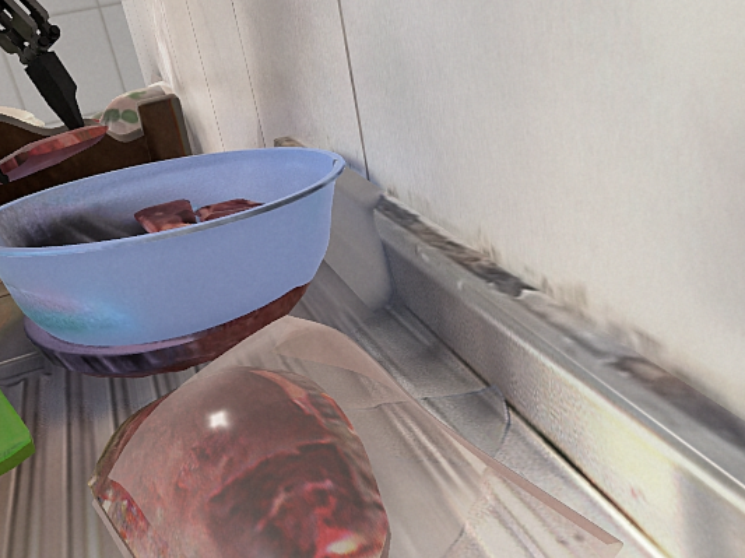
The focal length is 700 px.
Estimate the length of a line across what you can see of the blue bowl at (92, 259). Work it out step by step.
Physical span ≈ 19.5 cm
Edges: (4, 285), (331, 212)
Span in pixels = √((331 - 4)² + (285 - 212)²) = 335 px
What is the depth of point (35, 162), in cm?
40.3
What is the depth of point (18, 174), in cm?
42.1
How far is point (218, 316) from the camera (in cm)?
40.5
